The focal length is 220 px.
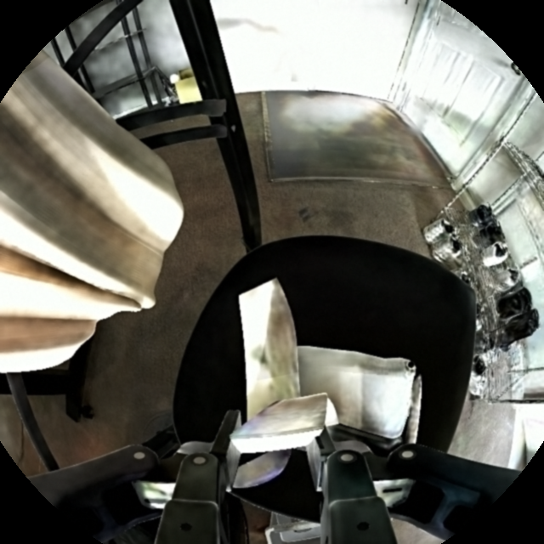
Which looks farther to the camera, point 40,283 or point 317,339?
point 317,339

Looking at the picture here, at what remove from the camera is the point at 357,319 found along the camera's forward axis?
0.275 metres

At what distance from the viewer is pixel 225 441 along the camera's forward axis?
0.203ft

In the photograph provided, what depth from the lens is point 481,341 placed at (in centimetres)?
59.1

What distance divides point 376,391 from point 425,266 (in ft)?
0.856

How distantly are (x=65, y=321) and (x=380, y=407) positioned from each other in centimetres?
24.8

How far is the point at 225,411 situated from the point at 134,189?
256 millimetres

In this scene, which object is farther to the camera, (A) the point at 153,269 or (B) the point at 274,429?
(A) the point at 153,269

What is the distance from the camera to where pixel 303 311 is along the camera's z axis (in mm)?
280

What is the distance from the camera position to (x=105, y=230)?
132 mm

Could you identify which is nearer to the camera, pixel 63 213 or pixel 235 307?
pixel 63 213

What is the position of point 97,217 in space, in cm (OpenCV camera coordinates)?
(-12.9, -4.0, 12.4)

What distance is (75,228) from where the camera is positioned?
97 millimetres

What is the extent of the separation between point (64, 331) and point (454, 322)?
1.559 ft

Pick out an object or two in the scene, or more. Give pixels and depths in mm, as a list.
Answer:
- tall shelves (141, 75): 849 mm
- black shoe (514, 324): 502 mm
- white trainer (497, 257): 599 mm
- shoe rack (484, 400): 492 mm

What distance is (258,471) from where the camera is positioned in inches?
5.98

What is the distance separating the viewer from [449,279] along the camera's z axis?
301mm

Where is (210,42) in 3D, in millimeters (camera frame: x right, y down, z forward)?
(-51, -191, 107)
